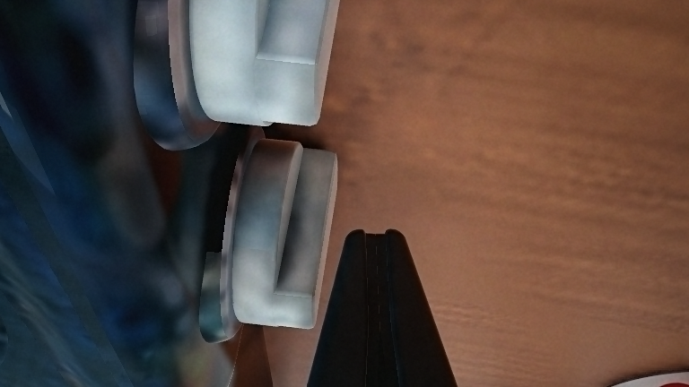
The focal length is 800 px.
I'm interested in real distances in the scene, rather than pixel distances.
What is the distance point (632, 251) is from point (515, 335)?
0.140 ft

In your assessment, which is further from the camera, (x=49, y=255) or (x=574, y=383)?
(x=574, y=383)

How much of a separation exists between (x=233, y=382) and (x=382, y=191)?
0.050 m

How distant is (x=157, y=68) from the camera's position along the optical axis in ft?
0.228

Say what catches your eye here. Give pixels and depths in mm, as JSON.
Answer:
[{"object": "stove knob", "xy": [292, 253], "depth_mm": 114}]

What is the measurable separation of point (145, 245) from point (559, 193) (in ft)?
0.245

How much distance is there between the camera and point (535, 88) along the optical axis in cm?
11.4

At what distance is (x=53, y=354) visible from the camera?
0.111 metres

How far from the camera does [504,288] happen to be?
0.534 ft

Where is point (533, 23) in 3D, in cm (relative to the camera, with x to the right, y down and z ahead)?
(2.5, -2.2, 10.4)

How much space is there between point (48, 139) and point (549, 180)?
0.087m

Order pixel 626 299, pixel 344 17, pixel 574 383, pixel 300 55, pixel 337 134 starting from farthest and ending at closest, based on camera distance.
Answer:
pixel 574 383
pixel 626 299
pixel 337 134
pixel 344 17
pixel 300 55

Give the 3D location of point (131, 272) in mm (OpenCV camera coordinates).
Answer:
(-23, 9, 87)

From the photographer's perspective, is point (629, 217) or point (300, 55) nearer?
point (300, 55)

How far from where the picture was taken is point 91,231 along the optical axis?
78 mm

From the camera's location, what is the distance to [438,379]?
2.72 inches

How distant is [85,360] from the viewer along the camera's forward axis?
10.5 cm

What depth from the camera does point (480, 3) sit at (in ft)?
0.336
